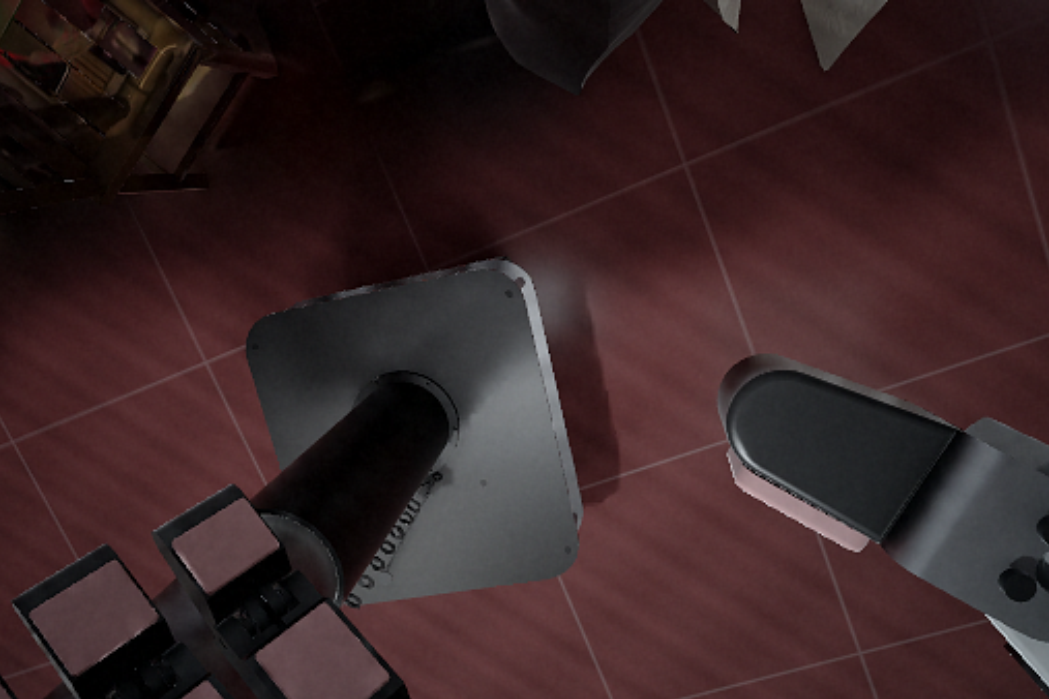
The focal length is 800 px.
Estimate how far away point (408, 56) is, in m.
1.675
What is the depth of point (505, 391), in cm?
141.5
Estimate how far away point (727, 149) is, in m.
1.632
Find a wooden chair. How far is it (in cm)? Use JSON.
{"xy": [127, 127], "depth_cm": 141.1}
